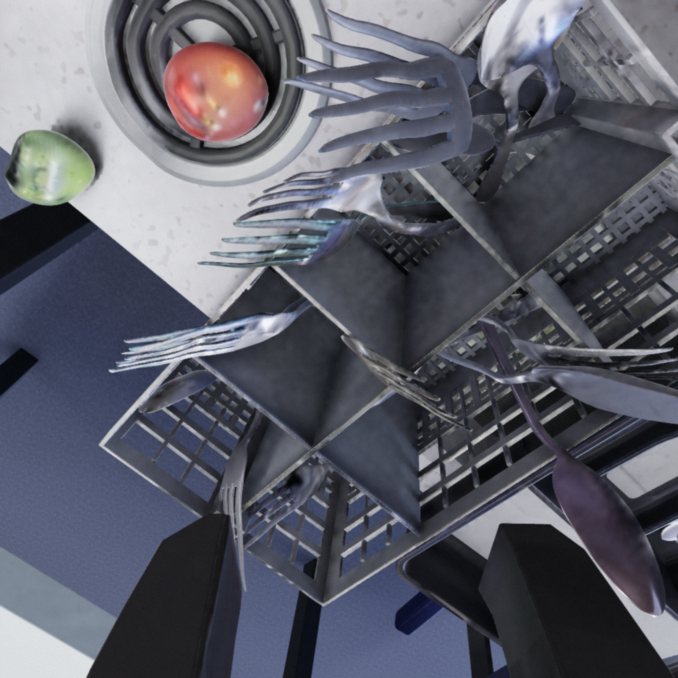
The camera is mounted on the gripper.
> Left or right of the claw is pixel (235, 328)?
left
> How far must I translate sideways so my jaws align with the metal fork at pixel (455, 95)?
right 1.0 inches
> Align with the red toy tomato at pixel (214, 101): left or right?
left
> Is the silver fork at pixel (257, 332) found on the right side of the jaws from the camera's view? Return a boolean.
false
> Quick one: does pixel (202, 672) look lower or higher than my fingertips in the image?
lower
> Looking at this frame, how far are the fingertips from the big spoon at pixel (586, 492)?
4.7 inches
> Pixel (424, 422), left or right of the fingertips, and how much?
right 1.8 inches
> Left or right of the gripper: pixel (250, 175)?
left
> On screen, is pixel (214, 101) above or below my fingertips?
above
